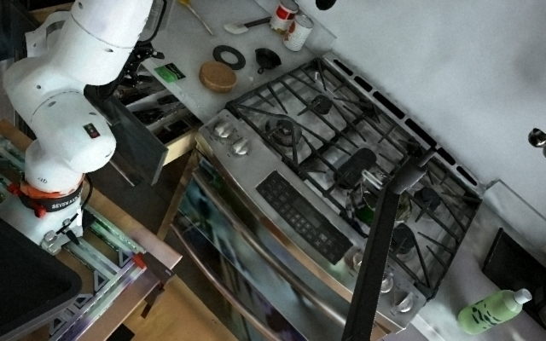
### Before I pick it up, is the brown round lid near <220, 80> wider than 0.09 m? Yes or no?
yes

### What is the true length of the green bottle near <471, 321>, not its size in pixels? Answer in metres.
0.21

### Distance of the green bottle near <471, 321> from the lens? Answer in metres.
1.18

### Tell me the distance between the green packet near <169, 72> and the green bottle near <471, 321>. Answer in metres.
1.09

